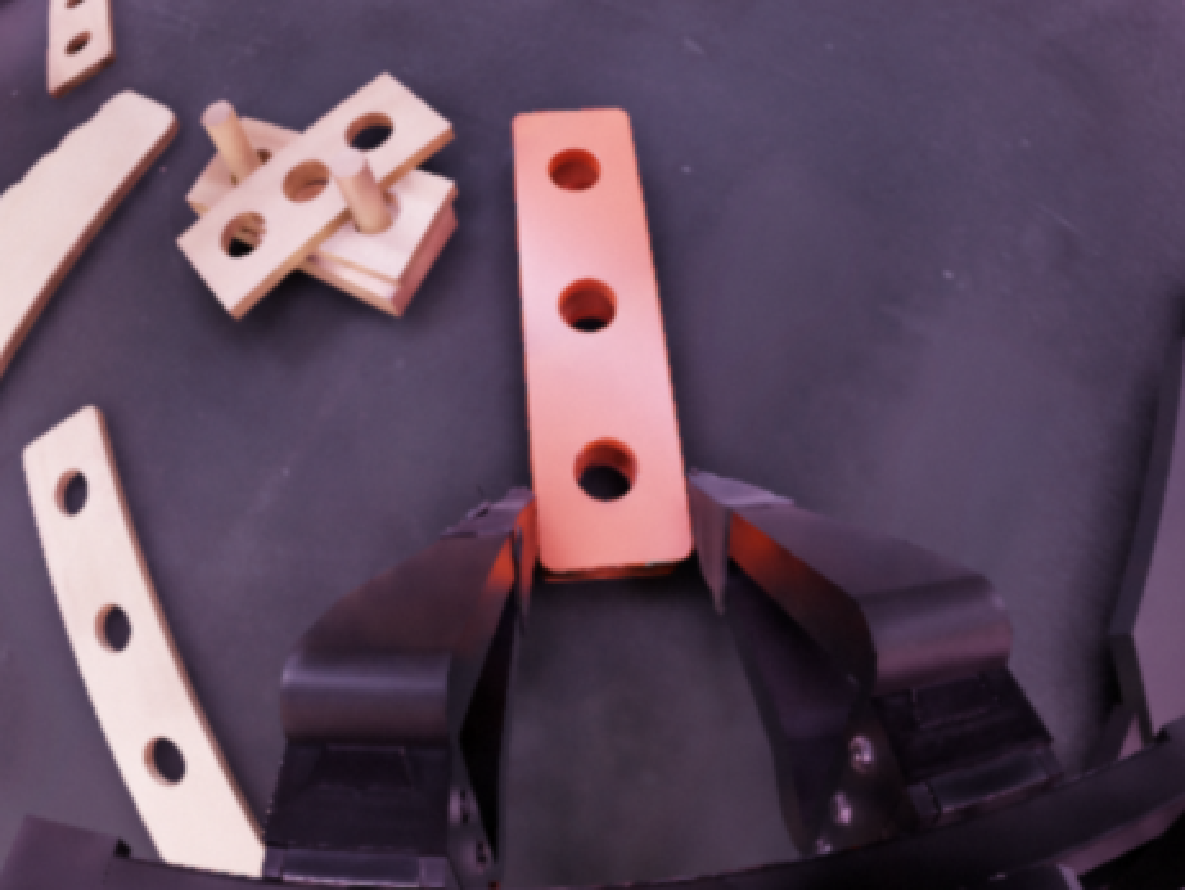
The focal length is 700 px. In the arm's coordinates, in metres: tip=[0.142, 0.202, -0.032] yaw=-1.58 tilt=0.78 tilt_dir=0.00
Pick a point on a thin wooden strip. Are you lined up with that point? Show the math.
Thin wooden strip: at (286, 219)
Going straight down, the gripper lands at: (605, 496)
Offset right in the image ≈ -0.071 m
Offset up in the image ≈ 0.065 m
Image right, in the arm's axes = (cos(yaw), sin(yaw)) = (cos(-1.58), sin(-1.58)) = (-0.009, -1.000)
Image up, in the arm's axes = (-sin(yaw), cos(yaw)) = (1.000, -0.009)
Move = offset right × image right + offset up × image up = -0.071 × (-0.009, -1.000) + 0.065 × (1.000, -0.009) = (0.066, 0.070) m
Goal = tip + move = (0.142, 0.202) + (0.066, 0.070) = (0.208, 0.272) m
Distance to move = √(0.066² + 0.070²) = 0.096 m
Lined up (within 0.02 m)? 0.096 ≥ 0.02, so no
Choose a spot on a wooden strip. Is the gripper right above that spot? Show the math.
Wooden strip: at (415, 227)
Going straight down, the gripper lands at: (605, 496)
Offset right in the image ≈ -0.040 m
Offset up in the image ≈ 0.063 m
Image right, in the arm's axes = (cos(yaw), sin(yaw)) = (cos(-1.58), sin(-1.58)) = (-0.009, -1.000)
Image up, in the arm's axes = (-sin(yaw), cos(yaw)) = (1.000, -0.009)
Move = offset right × image right + offset up × image up = -0.040 × (-0.009, -1.000) + 0.063 × (1.000, -0.009) = (0.063, 0.039) m
Goal = tip + move = (0.142, 0.202) + (0.063, 0.039) = (0.205, 0.241) m
Distance to move = √(0.063² + 0.039²) = 0.074 m
Lined up (within 0.02 m)? 0.074 ≥ 0.02, so no
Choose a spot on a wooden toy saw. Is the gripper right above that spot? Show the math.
Wooden toy saw: at (55, 222)
Going straight down, the gripper lands at: (605, 496)
Offset right in the image ≈ -0.161 m
Offset up in the image ≈ 0.090 m
Image right, in the arm's axes = (cos(yaw), sin(yaw)) = (cos(-1.58), sin(-1.58)) = (-0.009, -1.000)
Image up, in the arm's axes = (-sin(yaw), cos(yaw)) = (1.000, -0.009)
Move = offset right × image right + offset up × image up = -0.161 × (-0.009, -1.000) + 0.090 × (1.000, -0.009) = (0.091, 0.160) m
Goal = tip + move = (0.142, 0.202) + (0.091, 0.160) = (0.233, 0.362) m
Distance to move = √(0.091² + 0.160²) = 0.184 m
Lined up (within 0.02 m)? 0.184 ≥ 0.02, so no
